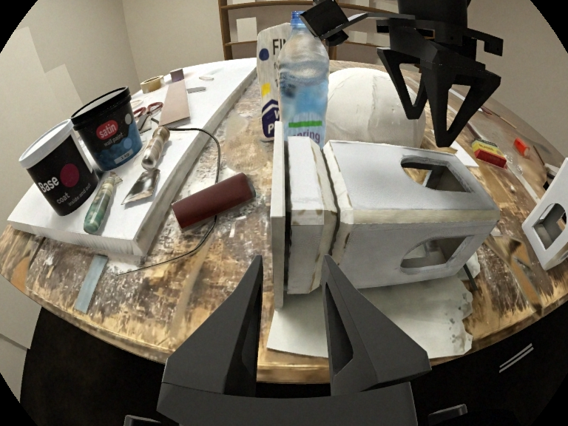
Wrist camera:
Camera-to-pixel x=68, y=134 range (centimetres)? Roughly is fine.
21

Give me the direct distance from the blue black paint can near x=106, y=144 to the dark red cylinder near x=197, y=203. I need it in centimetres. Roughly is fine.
22

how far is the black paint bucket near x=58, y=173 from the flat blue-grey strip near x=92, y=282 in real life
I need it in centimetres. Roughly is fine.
17

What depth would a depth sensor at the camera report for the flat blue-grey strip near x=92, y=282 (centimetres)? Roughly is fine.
21

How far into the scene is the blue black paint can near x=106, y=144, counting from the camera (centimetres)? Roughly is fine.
28

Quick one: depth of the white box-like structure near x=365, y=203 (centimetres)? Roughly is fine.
14

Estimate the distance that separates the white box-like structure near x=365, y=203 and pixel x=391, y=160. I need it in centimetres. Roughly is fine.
7

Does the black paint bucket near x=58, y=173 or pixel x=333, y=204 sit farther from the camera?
black paint bucket near x=58, y=173

